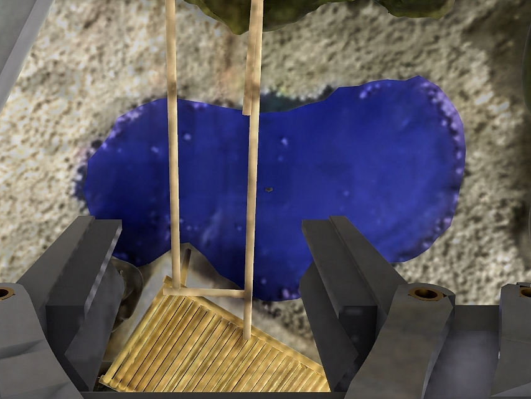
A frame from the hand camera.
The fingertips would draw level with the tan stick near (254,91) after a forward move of 3.8 cm.
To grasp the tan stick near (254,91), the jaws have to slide right.
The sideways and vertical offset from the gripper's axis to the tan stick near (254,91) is 1.4 cm right and 4.1 cm up.
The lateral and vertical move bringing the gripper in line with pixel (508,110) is 12.0 cm right and 2.7 cm up.
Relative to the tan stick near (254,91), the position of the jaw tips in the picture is lower.
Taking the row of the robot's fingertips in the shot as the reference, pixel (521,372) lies below it.
